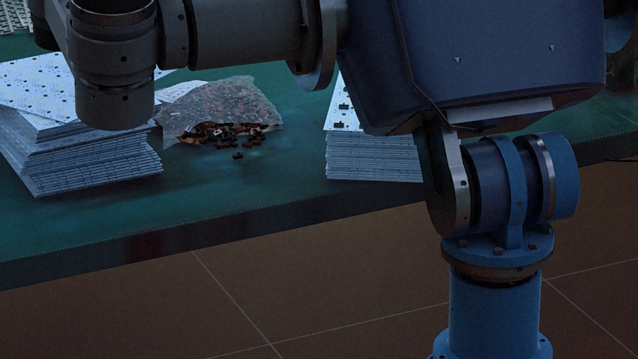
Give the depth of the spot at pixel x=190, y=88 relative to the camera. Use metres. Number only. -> 2.44
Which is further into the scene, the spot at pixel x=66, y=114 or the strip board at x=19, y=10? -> strip board at x=19, y=10
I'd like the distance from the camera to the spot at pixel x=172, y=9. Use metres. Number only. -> 1.79
